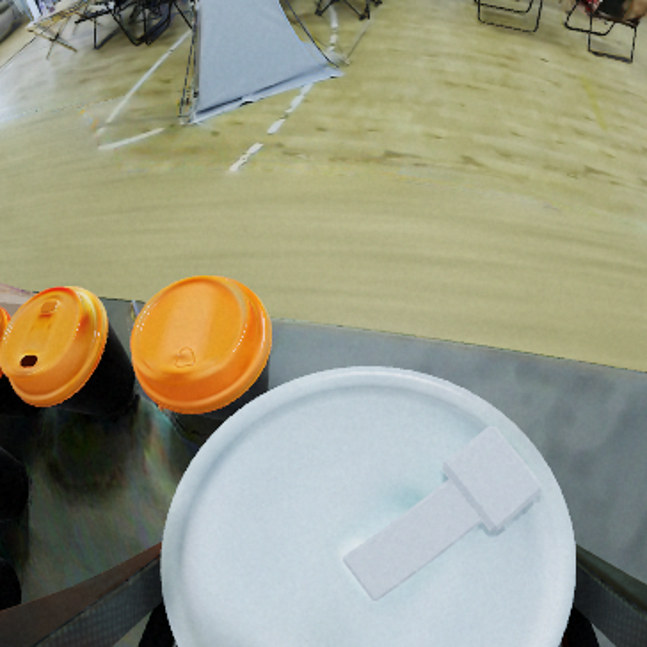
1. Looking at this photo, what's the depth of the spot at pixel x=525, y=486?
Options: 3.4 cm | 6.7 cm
6.7 cm
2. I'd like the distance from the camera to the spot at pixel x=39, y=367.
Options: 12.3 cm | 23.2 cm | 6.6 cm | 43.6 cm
23.2 cm
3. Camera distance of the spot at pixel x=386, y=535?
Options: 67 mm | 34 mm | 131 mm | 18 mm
67 mm
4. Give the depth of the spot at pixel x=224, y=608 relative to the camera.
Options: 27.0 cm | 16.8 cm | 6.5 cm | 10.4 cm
6.5 cm
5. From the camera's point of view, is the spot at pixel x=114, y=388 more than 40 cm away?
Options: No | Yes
No
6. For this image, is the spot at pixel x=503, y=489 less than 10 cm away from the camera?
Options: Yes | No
Yes
